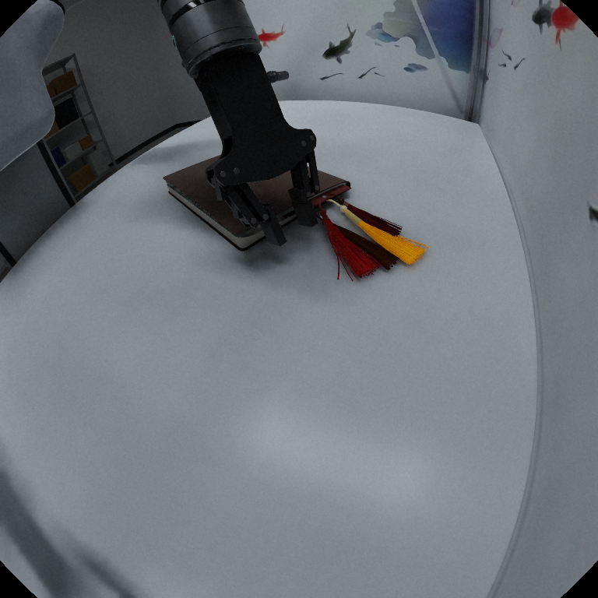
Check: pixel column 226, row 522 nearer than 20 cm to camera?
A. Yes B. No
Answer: A
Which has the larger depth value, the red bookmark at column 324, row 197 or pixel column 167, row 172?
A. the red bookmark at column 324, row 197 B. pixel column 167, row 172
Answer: B
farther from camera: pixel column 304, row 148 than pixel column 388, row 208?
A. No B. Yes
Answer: A
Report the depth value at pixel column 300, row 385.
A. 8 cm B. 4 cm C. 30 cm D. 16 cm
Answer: D
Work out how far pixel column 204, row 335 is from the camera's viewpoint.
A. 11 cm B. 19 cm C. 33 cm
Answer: B
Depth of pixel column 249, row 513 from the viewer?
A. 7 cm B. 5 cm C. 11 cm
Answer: C
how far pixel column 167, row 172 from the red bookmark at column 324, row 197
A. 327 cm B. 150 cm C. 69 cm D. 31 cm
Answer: D
